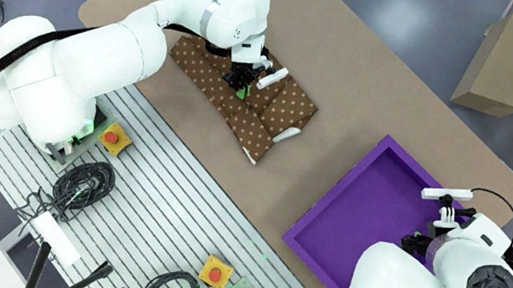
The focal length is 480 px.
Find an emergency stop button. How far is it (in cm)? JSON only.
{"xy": [209, 274], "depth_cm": 128.7}
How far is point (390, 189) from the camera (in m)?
1.251
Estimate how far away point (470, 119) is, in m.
2.113
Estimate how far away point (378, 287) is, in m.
0.700
